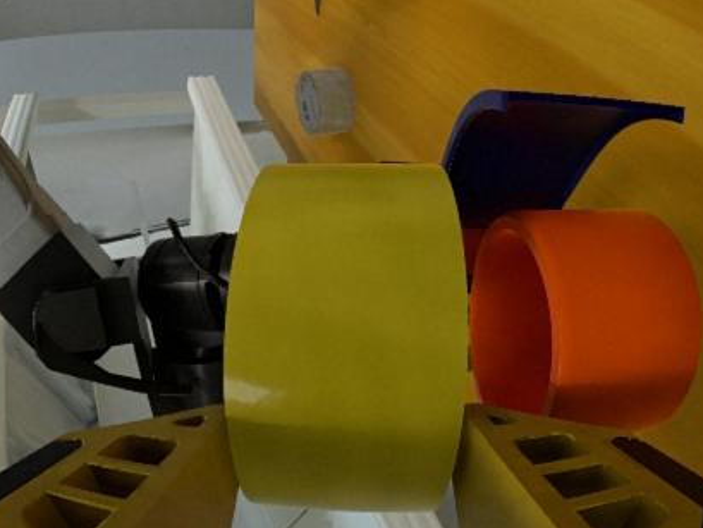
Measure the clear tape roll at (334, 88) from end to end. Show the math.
Physical span ≈ 8.2 cm
Edges: (320, 68), (330, 133)
Apparent span = √((330 − 320)² + (133 − 68)²) = 66 px
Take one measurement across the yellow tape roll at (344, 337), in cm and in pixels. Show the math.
Physical span ≈ 4.5 cm
Edges: (225, 337), (467, 337)
Apparent span = 467 − 225 = 242 px
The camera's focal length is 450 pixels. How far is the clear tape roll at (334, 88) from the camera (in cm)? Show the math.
Depth = focal length × physical span ÷ apparent span = 450 × 8.2 ÷ 66 = 55.9 cm
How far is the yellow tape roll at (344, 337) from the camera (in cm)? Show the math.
Depth = focal length × physical span ÷ apparent span = 450 × 4.5 ÷ 242 = 8.4 cm
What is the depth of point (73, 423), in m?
0.668
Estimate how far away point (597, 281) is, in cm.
9.4
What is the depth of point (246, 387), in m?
0.080
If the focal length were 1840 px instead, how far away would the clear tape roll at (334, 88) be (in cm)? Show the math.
Depth = focal length × physical span ÷ apparent span = 1840 × 8.2 ÷ 66 = 228.6 cm
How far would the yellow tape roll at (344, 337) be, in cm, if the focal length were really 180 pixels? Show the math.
Depth = focal length × physical span ÷ apparent span = 180 × 4.5 ÷ 242 = 3.3 cm
